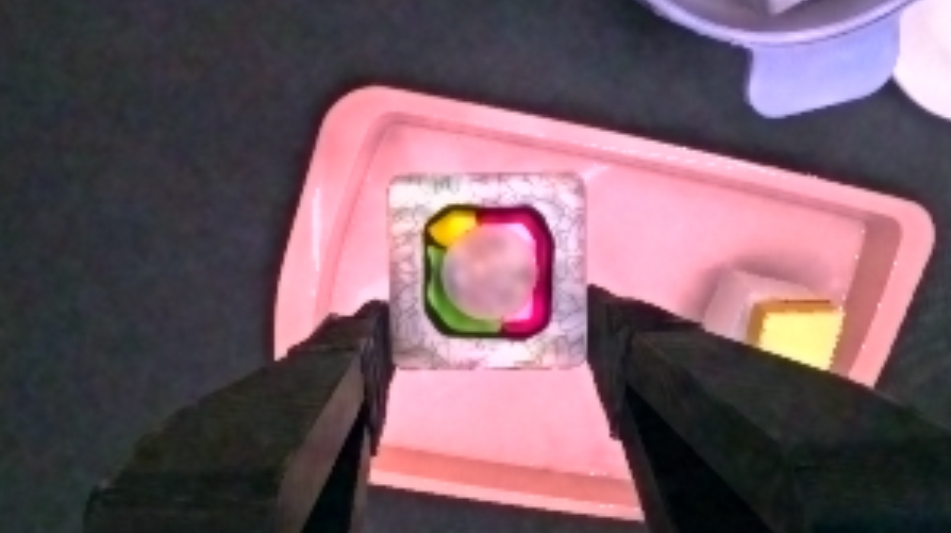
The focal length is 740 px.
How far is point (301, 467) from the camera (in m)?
0.083
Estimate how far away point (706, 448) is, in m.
0.093
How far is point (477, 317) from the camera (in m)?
0.140
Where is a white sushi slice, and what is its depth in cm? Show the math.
Position in the image: (489, 301)
Edge pixels: (389, 271), (586, 271)
Size in the image = 586 − 389 = 197 px
Real size ≈ 3.7 cm
Distance = focal length × real size / size in the image = 740 × 3.7 / 197 = 13.9 cm
